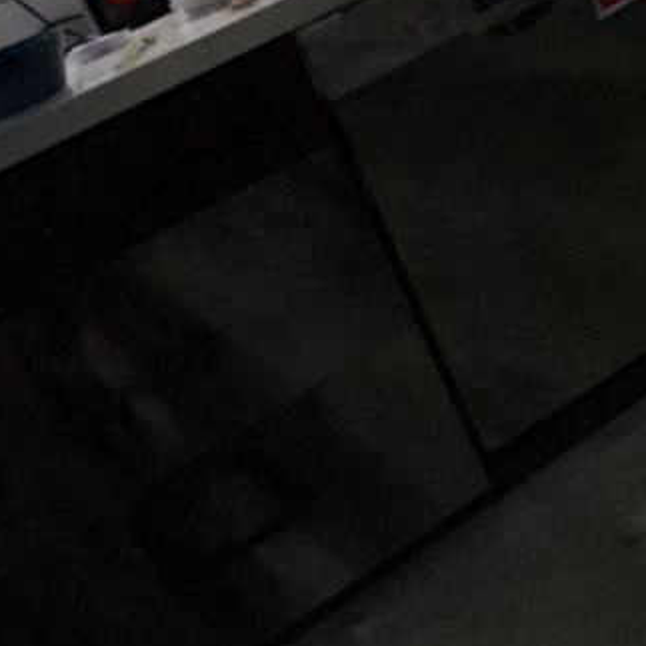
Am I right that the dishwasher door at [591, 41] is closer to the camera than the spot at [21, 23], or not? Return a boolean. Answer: true
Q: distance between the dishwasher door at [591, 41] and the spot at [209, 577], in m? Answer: 0.91 meters
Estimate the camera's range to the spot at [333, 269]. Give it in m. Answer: 1.29 meters
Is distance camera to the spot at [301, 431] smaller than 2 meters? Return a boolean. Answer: true
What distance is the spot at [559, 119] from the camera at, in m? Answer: 1.31 meters
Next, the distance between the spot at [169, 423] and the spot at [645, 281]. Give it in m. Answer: 0.75 meters
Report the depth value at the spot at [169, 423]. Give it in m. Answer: 1.29 meters
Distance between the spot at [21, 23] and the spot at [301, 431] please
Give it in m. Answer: 0.84 meters
